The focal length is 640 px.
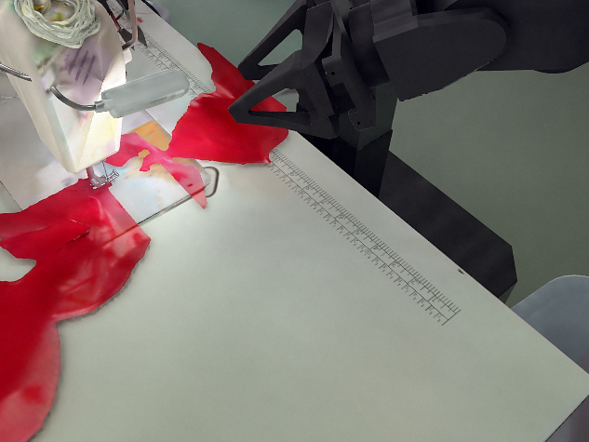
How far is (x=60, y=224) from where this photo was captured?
0.628m

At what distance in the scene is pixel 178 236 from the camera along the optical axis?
0.633 metres

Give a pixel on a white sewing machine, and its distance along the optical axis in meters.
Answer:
[70,122], 0.552 meters

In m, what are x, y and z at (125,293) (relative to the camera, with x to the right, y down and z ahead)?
(-0.155, 0.067, 0.590)

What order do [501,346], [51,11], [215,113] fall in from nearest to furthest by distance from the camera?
1. [51,11]
2. [501,346]
3. [215,113]

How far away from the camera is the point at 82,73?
1.741ft

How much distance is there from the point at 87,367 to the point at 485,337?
346 millimetres

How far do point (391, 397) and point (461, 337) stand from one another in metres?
0.090

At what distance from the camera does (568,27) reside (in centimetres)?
40.2

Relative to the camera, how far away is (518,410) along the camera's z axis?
1.739 feet

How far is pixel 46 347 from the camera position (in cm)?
54.8

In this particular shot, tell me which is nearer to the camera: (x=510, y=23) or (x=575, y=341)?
(x=510, y=23)

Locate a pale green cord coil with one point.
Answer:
(81, 18)

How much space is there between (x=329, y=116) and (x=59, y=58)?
223 millimetres

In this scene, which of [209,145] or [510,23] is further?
[209,145]

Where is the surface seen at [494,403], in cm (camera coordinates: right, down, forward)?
(16.6, 15.1, 53.3)

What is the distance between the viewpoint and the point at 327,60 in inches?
16.16

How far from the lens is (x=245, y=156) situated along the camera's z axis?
699mm

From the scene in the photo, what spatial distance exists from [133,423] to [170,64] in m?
0.457
